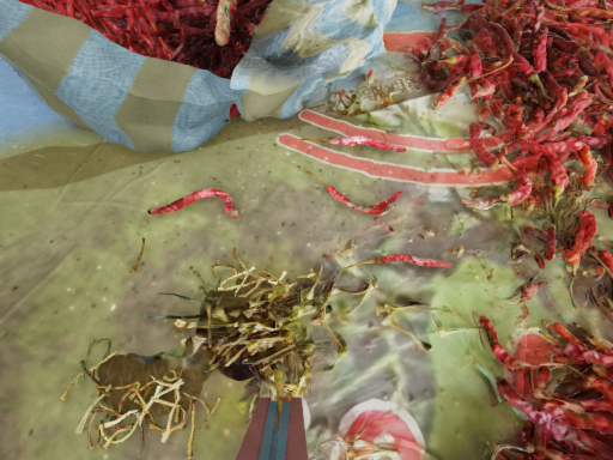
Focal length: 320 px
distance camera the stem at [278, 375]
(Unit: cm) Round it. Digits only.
12
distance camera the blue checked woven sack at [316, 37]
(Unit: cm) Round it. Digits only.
36
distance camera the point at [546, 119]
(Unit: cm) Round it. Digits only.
37
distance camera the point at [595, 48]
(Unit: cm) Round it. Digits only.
37
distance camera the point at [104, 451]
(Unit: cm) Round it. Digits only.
24
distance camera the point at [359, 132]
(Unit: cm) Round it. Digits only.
38
